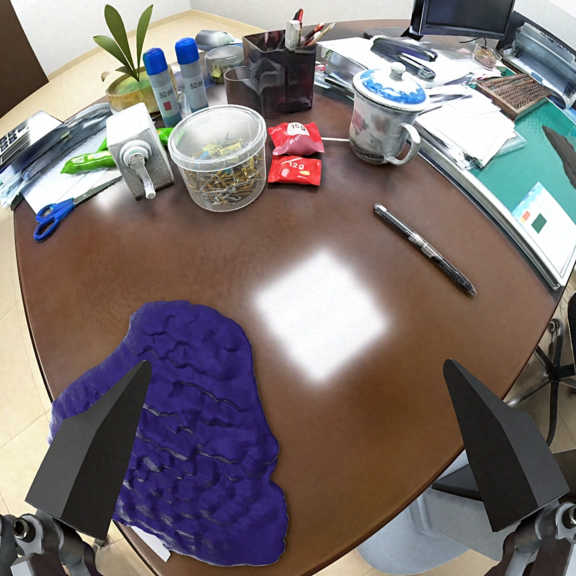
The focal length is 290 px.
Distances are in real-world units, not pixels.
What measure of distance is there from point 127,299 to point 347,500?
0.28 meters

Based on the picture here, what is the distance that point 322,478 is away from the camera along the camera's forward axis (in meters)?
0.21

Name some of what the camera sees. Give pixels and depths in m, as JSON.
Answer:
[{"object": "white rectangular container", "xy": [125, 141], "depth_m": 0.239}, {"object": "clear plastic container", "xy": [215, 142], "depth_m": 0.244}, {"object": "desk calculator", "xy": [16, 151], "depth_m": 0.283}, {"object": "dark pen holder", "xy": [266, 93], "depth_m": 0.330}]

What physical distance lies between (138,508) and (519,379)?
4.482 ft

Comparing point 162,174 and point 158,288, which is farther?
point 162,174

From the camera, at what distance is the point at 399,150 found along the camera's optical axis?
30.7 centimetres

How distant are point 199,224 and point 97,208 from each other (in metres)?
0.15

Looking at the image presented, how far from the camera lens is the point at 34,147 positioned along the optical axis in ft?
0.97

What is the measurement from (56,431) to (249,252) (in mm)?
278

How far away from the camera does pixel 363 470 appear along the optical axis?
8.30 inches

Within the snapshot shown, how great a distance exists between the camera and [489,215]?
12.40 inches

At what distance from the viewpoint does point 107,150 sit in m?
0.33

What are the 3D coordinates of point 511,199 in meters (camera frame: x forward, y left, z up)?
(0.307, -0.305, 0.121)

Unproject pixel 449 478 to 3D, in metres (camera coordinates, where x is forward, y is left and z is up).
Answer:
(0.505, -0.372, -0.437)

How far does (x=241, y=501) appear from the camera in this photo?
195 millimetres

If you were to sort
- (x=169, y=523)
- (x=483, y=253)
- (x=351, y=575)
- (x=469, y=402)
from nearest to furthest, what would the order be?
(x=469, y=402) < (x=169, y=523) < (x=483, y=253) < (x=351, y=575)

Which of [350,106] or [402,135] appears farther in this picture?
[350,106]

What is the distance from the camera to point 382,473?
8.23 inches
